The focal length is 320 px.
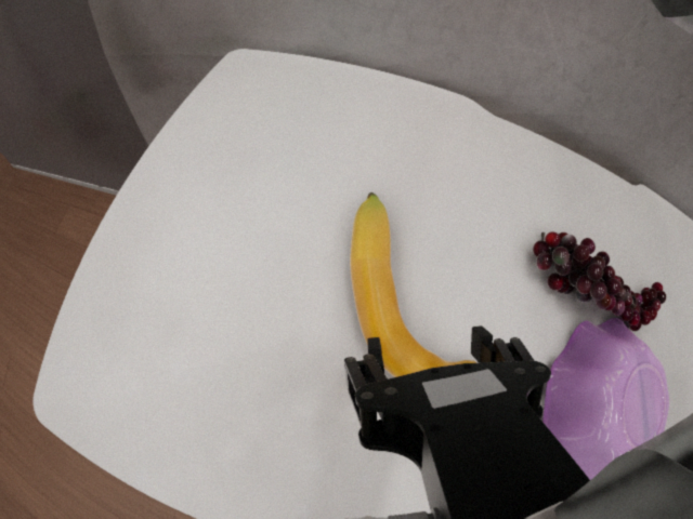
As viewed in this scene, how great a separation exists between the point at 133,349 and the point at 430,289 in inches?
11.43

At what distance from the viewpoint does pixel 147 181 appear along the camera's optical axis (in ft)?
1.061

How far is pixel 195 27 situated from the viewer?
1.357ft

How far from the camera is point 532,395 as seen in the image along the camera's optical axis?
0.124 metres

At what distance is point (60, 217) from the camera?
1.066 meters

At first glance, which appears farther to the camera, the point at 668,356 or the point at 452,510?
the point at 668,356

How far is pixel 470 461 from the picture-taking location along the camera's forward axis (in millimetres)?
80

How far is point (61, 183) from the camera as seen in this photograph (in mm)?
1138

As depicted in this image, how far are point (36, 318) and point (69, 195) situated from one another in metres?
0.598

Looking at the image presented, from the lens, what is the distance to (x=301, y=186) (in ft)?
1.104

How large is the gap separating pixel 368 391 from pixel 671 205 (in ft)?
2.491

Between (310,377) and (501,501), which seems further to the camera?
(310,377)

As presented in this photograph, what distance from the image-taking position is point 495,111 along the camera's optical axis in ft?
1.465

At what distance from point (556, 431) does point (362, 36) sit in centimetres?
55.0

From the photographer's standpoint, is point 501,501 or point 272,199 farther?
point 272,199

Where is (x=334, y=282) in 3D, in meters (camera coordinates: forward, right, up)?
(0.297, -0.011, -0.021)

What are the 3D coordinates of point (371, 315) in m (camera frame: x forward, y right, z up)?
(0.246, 0.020, -0.043)
